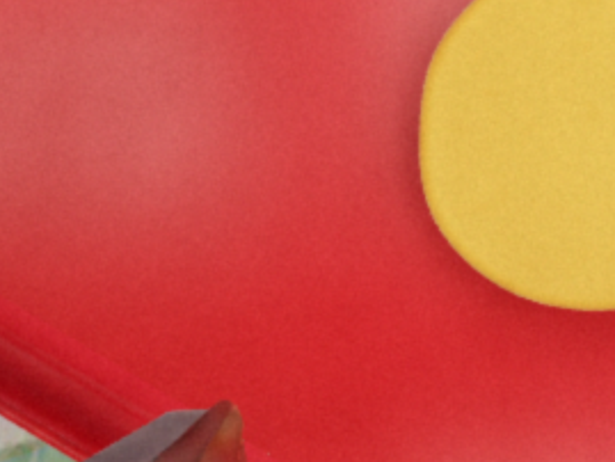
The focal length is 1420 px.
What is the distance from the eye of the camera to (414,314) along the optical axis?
0.600 feet

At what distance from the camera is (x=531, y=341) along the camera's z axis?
18.2 centimetres

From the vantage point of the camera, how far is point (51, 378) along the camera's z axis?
0.187m

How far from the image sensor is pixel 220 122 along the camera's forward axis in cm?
18.4

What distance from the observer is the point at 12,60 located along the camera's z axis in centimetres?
18.5

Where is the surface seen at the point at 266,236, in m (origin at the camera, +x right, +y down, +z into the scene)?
(-0.005, 0.001, 0.184)

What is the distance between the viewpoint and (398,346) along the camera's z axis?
183mm

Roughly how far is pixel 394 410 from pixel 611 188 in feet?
0.134

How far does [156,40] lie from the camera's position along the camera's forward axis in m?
0.184

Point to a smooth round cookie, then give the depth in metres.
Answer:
[563,97], 0.169 metres

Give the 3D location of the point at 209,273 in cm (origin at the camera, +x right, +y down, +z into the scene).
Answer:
(-1.2, 0.5, 18.5)

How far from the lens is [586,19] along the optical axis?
6.64 inches
